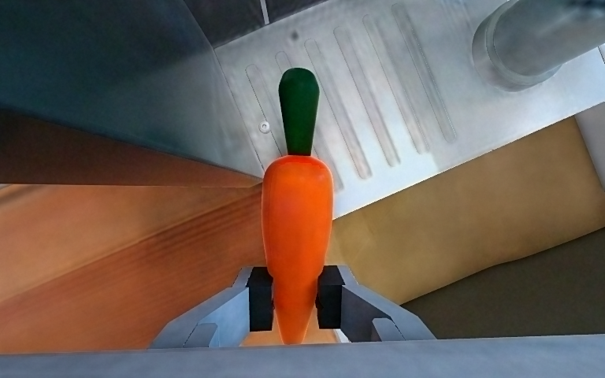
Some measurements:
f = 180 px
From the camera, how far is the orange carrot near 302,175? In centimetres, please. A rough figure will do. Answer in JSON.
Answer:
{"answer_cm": 6}
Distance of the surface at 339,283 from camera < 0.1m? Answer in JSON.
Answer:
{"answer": true}
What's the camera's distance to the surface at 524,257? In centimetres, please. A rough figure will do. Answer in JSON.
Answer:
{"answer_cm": 21}
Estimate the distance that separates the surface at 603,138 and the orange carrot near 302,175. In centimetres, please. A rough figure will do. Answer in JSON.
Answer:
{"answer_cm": 34}
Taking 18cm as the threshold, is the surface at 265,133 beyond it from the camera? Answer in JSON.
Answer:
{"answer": false}
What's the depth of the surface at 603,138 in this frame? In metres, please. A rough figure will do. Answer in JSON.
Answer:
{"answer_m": 0.19}
